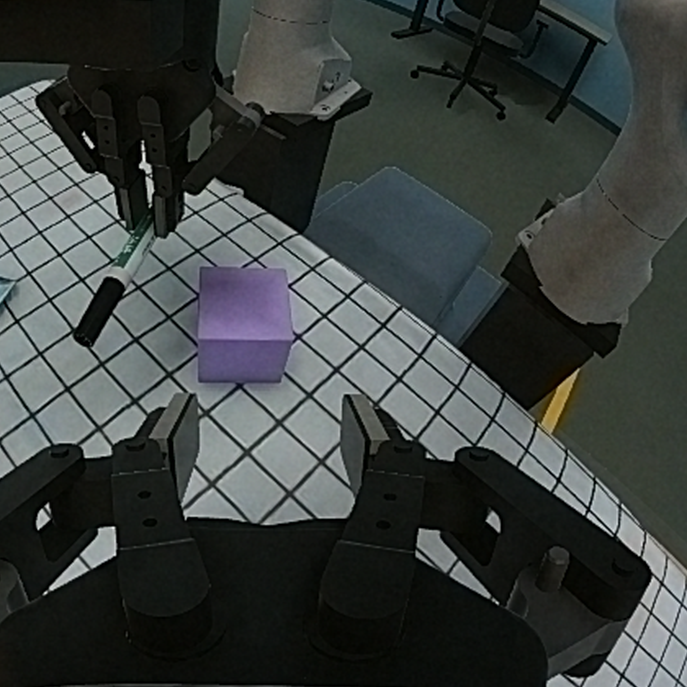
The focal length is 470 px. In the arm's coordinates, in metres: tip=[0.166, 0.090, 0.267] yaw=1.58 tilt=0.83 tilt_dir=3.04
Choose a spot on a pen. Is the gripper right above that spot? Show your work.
Pen: at (123, 267)
Spot straight below the gripper: (235, 532)
Error right in the picture ≈ -0.080 m
Error up in the picture ≈ 0.119 m
Picture right, in the arm's axes = (cos(yaw), sin(yaw)) = (cos(1.58), sin(1.58)) = (-0.009, 1.000)
Picture up, in the arm's axes = (-sin(yaw), cos(yaw)) = (-1.000, -0.009)
Move = error right × picture right + error up × picture up = -0.080 × (-0.009, 1.000) + 0.119 × (-1.000, -0.009) = (-0.118, -0.081) m
New position = tip + move = (0.166, 0.090) + (-0.118, -0.081) = (0.048, 0.009) m
Distance to move = √((-0.118)² + (-0.081)²) = 0.143 m
Lined up (within 0.02 m)? 0.143 ≥ 0.02, so no
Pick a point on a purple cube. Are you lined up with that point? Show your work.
Purple cube: at (254, 318)
Spot straight below the gripper: (235, 532)
Error right in the picture ≈ 0.004 m
Error up in the picture ≈ 0.145 m
Picture right, in the arm's axes = (cos(yaw), sin(yaw)) = (cos(1.58), sin(1.58)) = (-0.009, 1.000)
Picture up, in the arm's axes = (-sin(yaw), cos(yaw)) = (-1.000, -0.009)
Move = error right × picture right + error up × picture up = 0.004 × (-0.009, 1.000) + 0.145 × (-1.000, -0.009) = (-0.145, 0.003) m
New position = tip + move = (0.166, 0.090) + (-0.145, 0.003) = (0.021, 0.093) m
Distance to move = √((-0.145)² + 0.003²) = 0.145 m
Lined up (within 0.02 m)? 0.145 ≥ 0.02, so no
